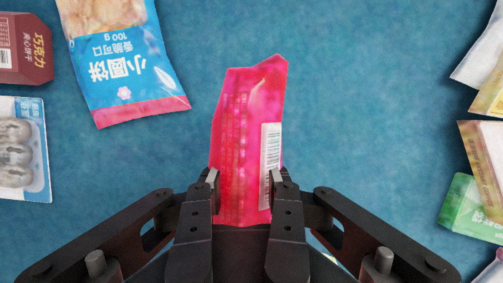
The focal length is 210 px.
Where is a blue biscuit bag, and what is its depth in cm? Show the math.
Position in the image: (103, 57)
Endpoints: (74, 68), (163, 42)
Apparent span = sqrt((163 - 74)^2 + (68 - 42)^2) = 93 px
Actual span ≈ 10.5 cm
Distance = focal length * actual span / apparent span = 210 * 10.5 / 93 = 23.7 cm
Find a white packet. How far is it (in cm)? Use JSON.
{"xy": [476, 72], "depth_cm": 21.8}
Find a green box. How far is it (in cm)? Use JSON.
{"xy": [470, 210], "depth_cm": 24.4}
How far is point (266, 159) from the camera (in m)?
0.132
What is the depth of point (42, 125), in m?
0.249
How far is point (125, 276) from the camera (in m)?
0.084
